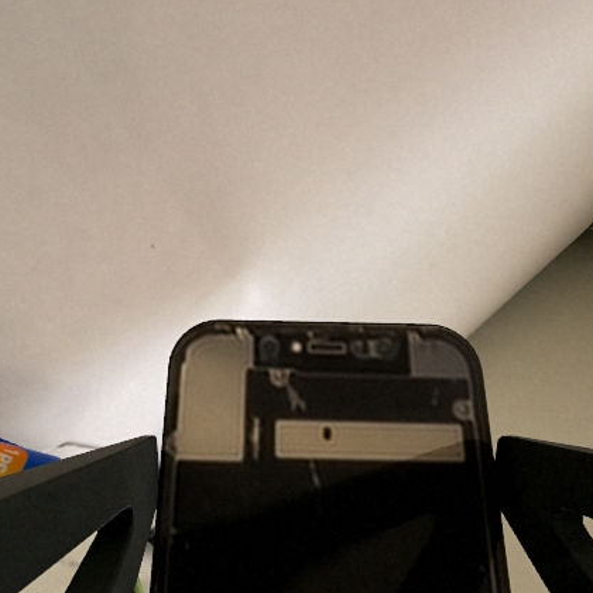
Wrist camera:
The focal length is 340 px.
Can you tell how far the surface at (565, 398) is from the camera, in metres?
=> Approximately 1.5 meters
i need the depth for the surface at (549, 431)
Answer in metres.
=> Approximately 1.4 meters
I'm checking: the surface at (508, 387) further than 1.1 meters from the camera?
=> Yes
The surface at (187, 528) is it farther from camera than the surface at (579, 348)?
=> No
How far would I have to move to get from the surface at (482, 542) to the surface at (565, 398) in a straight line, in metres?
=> Approximately 1.8 meters
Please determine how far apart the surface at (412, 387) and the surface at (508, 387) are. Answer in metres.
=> Approximately 1.8 meters
